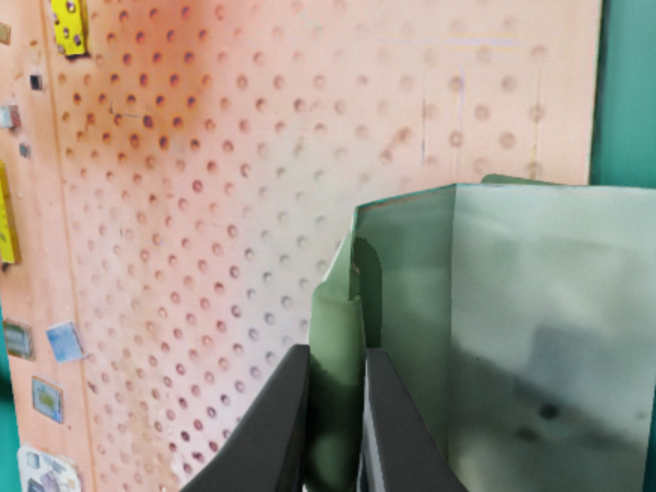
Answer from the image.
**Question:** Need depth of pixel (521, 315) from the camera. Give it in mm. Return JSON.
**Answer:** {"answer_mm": 125}

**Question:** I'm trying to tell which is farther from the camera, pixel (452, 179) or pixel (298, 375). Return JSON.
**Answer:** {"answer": "pixel (452, 179)"}

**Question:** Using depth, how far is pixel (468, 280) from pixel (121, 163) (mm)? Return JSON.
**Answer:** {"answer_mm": 100}

